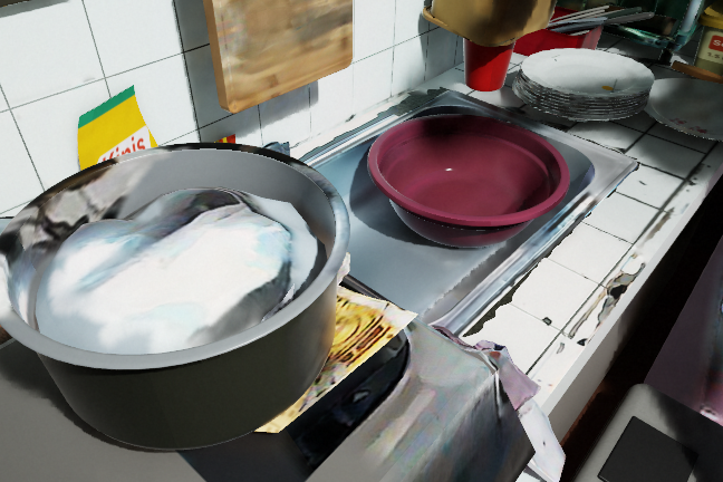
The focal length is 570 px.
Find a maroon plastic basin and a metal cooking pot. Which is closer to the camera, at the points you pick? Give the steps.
Maroon plastic basin: at (494, 165), depth ≈ 107.1 cm
Metal cooking pot: at (233, 240), depth ≈ 38.4 cm
Compare the depths: 38.4 < 107.1
Closer to the camera: metal cooking pot
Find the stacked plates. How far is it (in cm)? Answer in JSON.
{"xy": [562, 67], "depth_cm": 112.7}
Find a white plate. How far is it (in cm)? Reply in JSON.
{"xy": [710, 108], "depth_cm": 111.0}
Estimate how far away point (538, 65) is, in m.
1.11
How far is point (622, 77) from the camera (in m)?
1.08
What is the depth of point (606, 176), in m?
0.92
